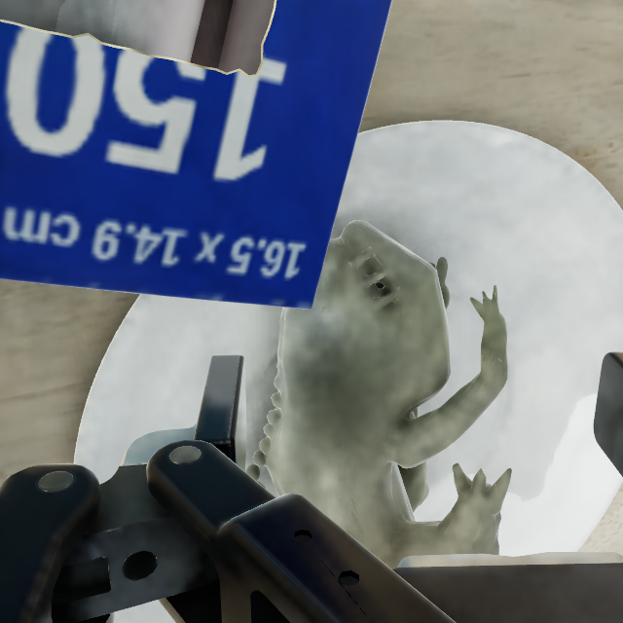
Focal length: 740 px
Quick one: depth of the spot at (93,604), in centimeters? Reply in plain English.
Maybe 11 cm.
how about the spot at (209,350), is it farther than 9 cm from the camera
Yes
I want the one farther from the camera, the spot at (15,586) or the spot at (150,501). Reply in plain English.
Farther: the spot at (150,501)
Between the spot at (494,509) and the spot at (574,433), how much farther out is the latter, in centimeters? Reply in plain English.
7 cm more distance.
Report the depth value at the spot at (595,305). In centimeters, please. Reply in plain English.
The camera is 23 cm from the spot at (595,305).
